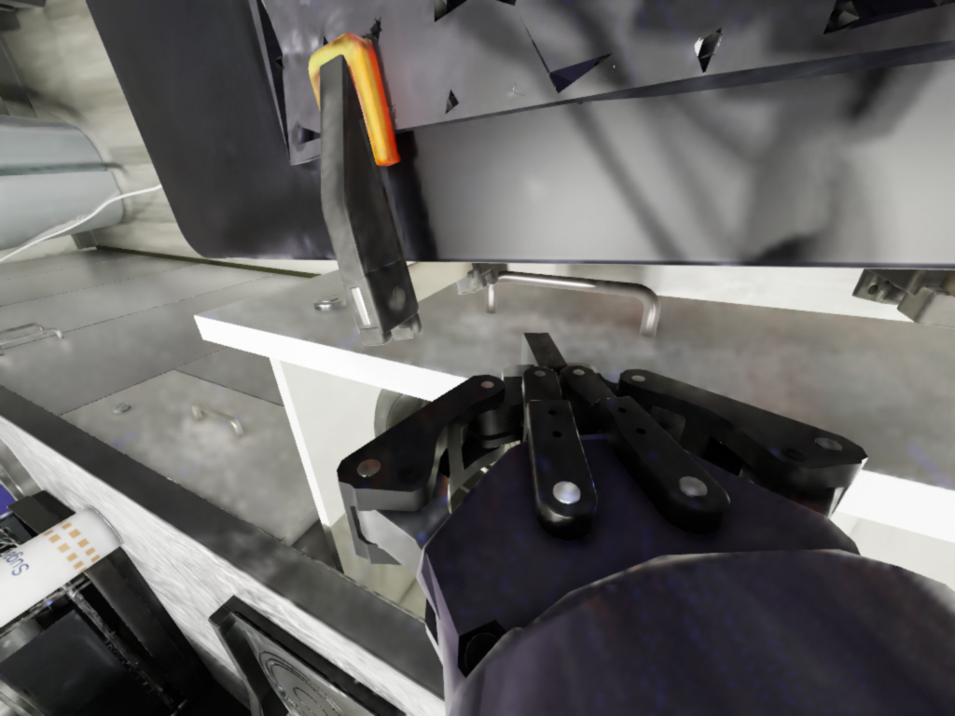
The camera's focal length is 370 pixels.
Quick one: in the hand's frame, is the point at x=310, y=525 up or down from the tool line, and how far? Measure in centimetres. down 26.9
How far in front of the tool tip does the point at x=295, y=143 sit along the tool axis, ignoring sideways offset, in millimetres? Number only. 39
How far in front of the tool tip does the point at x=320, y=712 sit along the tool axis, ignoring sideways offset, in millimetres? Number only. 34
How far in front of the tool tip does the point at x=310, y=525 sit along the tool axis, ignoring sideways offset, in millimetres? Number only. 142
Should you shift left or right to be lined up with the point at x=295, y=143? left
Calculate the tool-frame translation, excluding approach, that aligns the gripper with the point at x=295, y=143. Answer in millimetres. left 105; up 87
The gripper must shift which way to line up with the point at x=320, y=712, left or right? left
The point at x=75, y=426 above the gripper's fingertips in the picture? no
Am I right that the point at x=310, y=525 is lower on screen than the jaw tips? yes
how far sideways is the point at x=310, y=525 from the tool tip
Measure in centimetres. left 20.2
